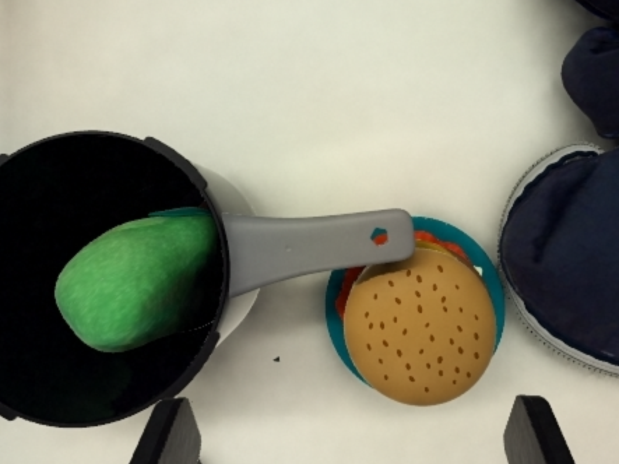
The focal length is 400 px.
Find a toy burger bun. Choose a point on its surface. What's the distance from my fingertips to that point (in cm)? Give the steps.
Where the fingertips would meet: at (352, 380), depth ~ 10.6 cm
Toy burger bun: at (417, 357), depth ~ 16.4 cm
Forward = object depth - fingertip depth = 16.4 - 10.6 = 5.8 cm
Right of the fingertips ~ 2.6 cm
Down from the fingertips ~ 1.9 cm
Distance = sqrt(forward**2 + right**2 + down**2) = sqrt(5.8**2 + 2.6**2 + 1.9**2) = 6.6 cm
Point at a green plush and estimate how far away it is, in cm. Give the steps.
Location: (139, 267)
Edge pixels: (121, 225), (164, 336)
Size in pixels = sqrt((164 - 121)**2 + (336 - 225)**2) = 119 px
True size ~ 5.8 cm
Distance from the camera = focal length * true size / size in pixels = 400 * 5.8 / 119 = 19.5 cm
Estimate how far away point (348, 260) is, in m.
0.16
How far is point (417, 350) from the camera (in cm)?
16.4
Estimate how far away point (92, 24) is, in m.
0.26
